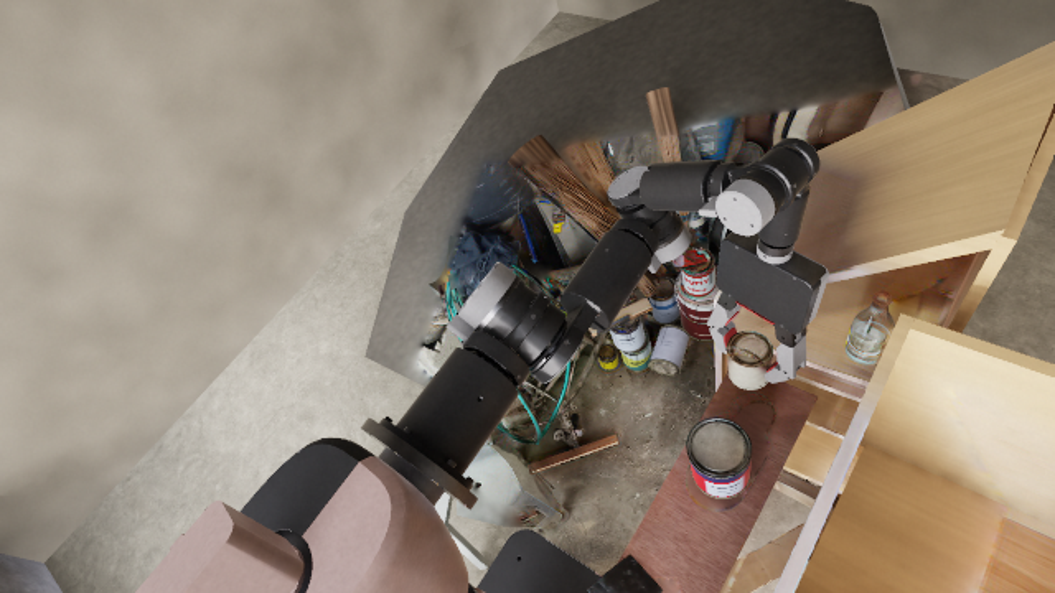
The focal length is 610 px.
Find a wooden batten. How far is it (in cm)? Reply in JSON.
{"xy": [609, 443], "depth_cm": 200.3}
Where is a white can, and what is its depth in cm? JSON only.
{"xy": [666, 345], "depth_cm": 204.8}
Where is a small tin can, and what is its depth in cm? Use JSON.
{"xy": [747, 378], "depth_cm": 102.3}
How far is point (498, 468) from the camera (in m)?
1.782
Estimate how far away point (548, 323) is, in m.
0.782
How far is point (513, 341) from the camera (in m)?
0.770
